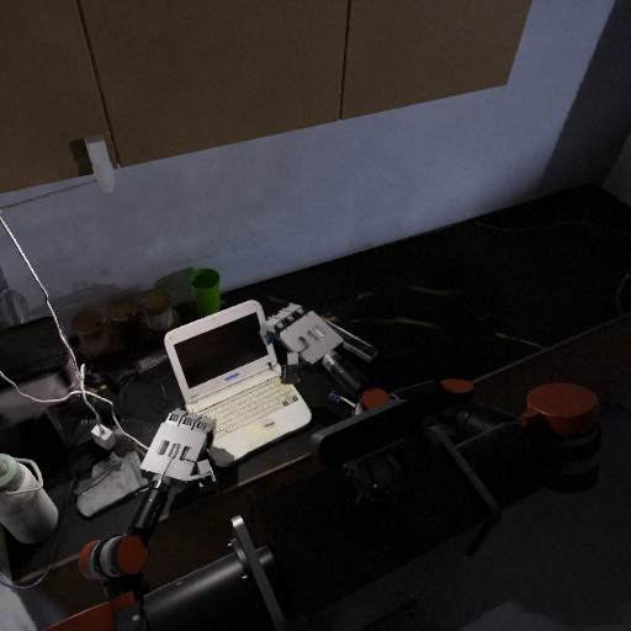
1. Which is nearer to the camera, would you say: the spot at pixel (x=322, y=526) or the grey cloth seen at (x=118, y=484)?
The spot at pixel (x=322, y=526) sits closer.
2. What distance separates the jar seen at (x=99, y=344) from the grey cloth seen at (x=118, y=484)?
Just about 41.7cm.
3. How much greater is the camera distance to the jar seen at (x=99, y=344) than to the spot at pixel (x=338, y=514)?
By about 68.5cm.
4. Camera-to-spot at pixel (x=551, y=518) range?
Maybe 220.3cm.
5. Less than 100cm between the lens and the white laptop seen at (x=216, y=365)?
no
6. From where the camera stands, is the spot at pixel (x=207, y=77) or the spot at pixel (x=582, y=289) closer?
Should be the spot at pixel (x=207, y=77).
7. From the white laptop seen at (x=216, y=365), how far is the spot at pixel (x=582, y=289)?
121.9cm
